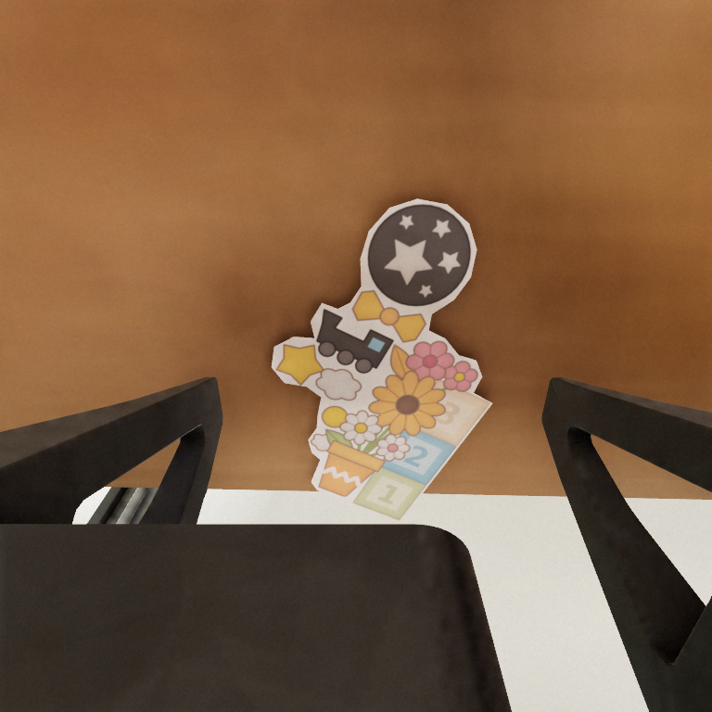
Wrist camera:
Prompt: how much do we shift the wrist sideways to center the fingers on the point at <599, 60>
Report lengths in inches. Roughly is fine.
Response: right 2 inches

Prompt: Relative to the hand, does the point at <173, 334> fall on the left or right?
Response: left

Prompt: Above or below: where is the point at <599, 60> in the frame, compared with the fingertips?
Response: above

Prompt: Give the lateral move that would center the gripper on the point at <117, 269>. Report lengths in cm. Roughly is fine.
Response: left 8 centimetres

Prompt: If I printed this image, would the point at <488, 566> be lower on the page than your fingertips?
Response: yes

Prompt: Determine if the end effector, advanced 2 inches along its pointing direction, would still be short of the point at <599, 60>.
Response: no

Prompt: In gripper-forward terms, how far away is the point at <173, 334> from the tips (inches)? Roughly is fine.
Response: 1 inch

